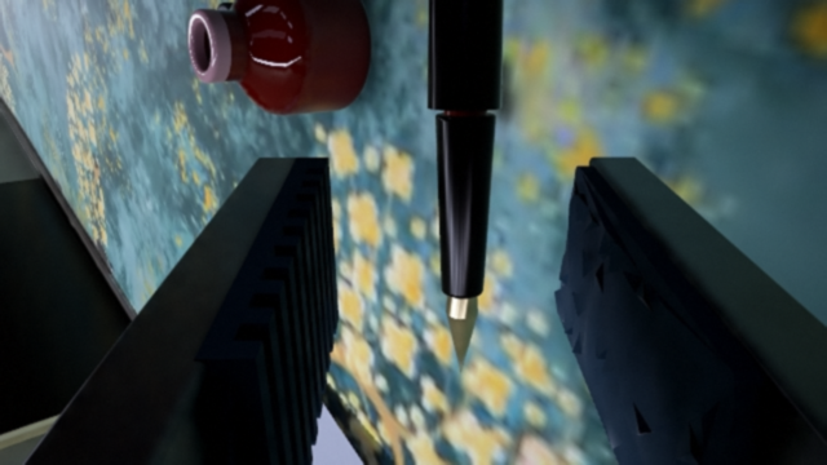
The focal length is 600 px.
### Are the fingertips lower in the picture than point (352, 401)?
no

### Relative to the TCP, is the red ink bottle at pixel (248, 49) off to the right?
no

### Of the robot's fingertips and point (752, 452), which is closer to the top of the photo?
the robot's fingertips

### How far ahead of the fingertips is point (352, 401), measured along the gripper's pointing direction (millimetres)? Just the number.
134

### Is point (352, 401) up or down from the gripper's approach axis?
down

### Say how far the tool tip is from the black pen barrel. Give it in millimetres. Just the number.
28

